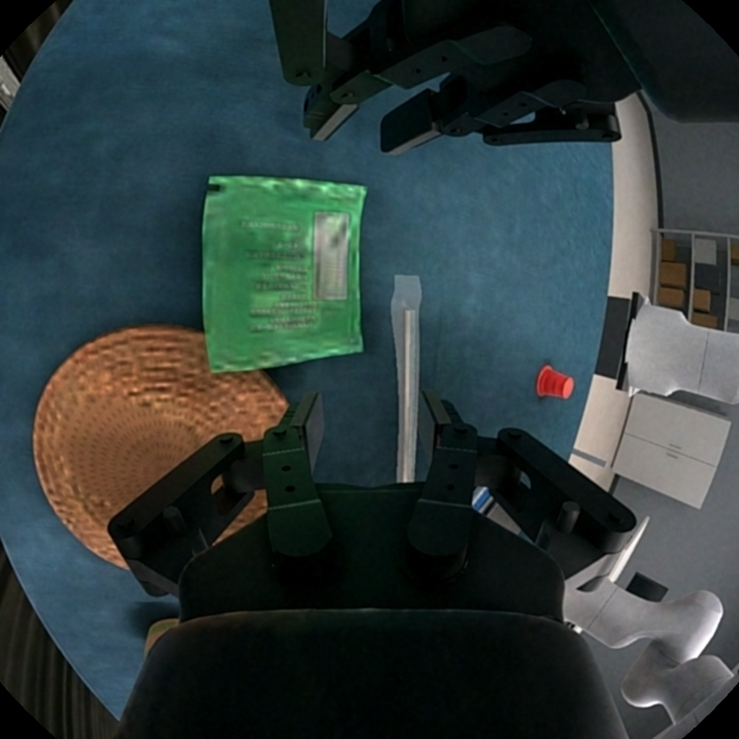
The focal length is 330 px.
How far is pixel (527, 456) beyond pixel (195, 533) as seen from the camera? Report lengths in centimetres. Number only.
2.0
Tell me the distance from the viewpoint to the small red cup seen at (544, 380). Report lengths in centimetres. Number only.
29.6
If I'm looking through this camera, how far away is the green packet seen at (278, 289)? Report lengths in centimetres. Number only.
15.7
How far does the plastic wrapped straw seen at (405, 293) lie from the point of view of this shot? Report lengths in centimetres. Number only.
20.0
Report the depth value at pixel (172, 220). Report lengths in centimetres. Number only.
12.8
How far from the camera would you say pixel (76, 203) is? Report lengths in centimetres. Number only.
10.0
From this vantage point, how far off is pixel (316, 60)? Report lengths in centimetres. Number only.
6.3
